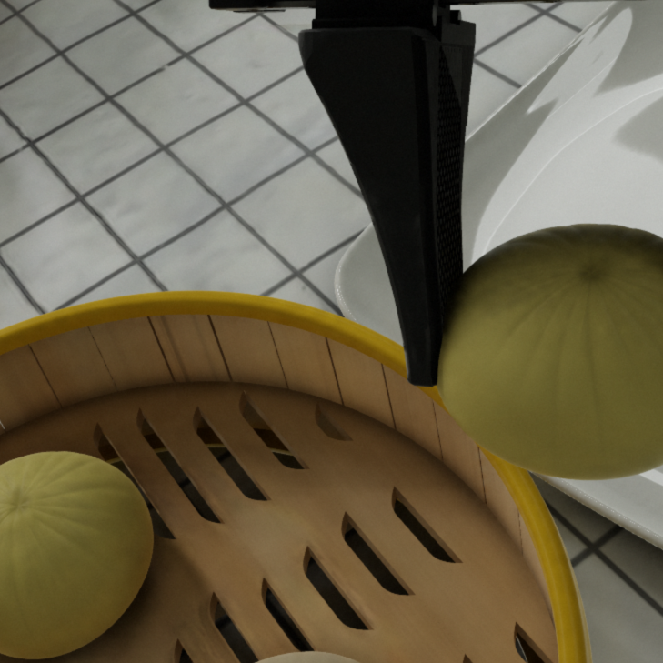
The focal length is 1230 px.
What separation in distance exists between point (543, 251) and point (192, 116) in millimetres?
291

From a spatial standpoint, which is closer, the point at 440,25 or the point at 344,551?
the point at 440,25

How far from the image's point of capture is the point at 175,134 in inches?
19.30

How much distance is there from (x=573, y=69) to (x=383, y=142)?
9.87 inches

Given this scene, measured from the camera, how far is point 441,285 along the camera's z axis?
0.24 metres

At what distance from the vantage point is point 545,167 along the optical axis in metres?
0.43

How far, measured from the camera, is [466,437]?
1.024 ft

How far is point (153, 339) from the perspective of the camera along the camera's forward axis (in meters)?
0.36

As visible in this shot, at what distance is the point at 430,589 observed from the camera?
12.35 inches

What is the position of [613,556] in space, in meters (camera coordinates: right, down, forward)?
(0.076, 0.060, 0.342)

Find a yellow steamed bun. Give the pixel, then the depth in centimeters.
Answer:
(3, 545), 29.7 centimeters

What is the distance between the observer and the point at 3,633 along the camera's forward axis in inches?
11.74

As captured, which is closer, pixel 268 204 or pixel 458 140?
pixel 458 140

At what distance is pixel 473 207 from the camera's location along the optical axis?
42.3cm

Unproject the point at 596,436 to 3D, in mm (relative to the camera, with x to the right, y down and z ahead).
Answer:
(46, 18, 220)

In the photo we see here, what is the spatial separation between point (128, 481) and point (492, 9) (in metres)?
0.28

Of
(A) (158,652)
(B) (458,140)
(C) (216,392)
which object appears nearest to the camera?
(B) (458,140)

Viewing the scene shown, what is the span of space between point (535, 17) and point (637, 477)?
0.23 meters
